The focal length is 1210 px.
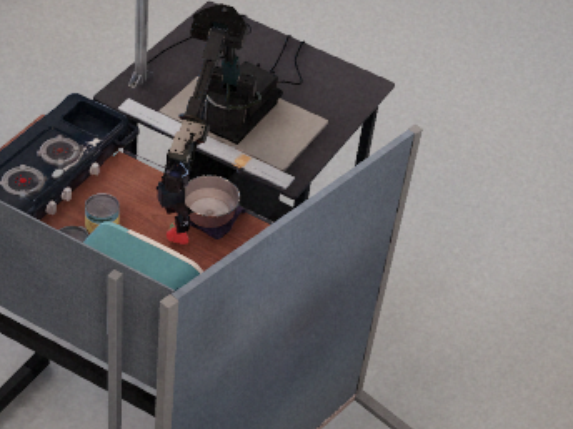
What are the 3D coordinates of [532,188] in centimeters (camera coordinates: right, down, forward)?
(76.3, -7.9, 372.8)

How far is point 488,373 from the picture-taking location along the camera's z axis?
3203mm

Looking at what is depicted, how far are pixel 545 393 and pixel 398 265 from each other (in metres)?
0.561

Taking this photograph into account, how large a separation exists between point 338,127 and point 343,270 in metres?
0.362

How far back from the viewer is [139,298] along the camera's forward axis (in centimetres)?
216.4

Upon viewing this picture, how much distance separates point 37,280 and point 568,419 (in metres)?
1.502

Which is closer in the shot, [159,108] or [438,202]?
[159,108]

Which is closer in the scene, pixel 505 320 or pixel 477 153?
pixel 505 320

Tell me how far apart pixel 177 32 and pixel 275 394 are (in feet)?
2.969

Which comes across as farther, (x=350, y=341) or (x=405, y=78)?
(x=405, y=78)

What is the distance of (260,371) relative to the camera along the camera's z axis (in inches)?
100.08

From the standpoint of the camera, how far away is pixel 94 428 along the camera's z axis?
298.1 cm

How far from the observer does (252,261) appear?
2.228 meters

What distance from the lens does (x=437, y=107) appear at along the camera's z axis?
3.962 meters

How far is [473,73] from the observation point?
161.74 inches

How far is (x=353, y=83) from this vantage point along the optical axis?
2870 millimetres

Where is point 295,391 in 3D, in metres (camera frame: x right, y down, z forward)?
(0.022, 0.399, 2.759)
